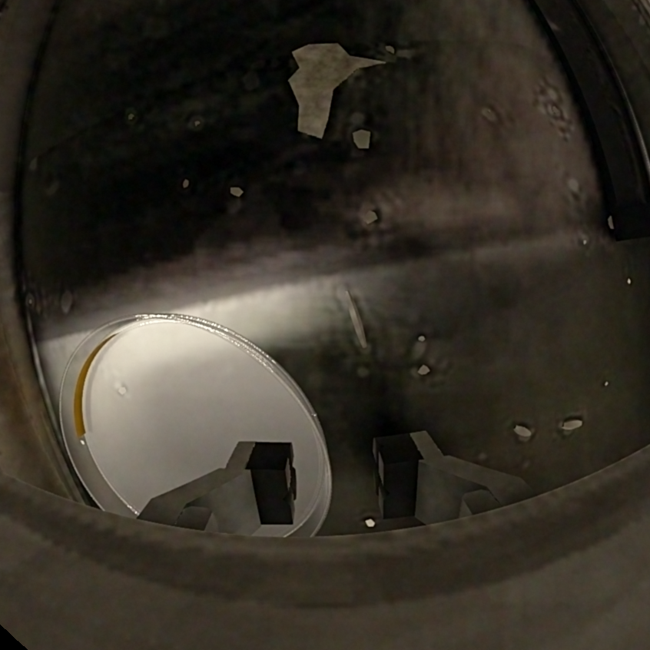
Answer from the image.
(1) With depth held fixed, what translation aligns the gripper with the spot at (234, 76)? In millimeters, please.
Solution: 32 millimetres to the left, then 116 millimetres up
(2) In the tool frame, what is the left/right and up/down move toward the spot at (237, 52)? In millimeters, please.
Solution: 32 millimetres to the left, then 126 millimetres up
(3) Is the spot at (127, 294) at a distance of less than 170 millimetres from the tips of the gripper fingers? Write 1 for yes and 0 for no.
Solution: 1
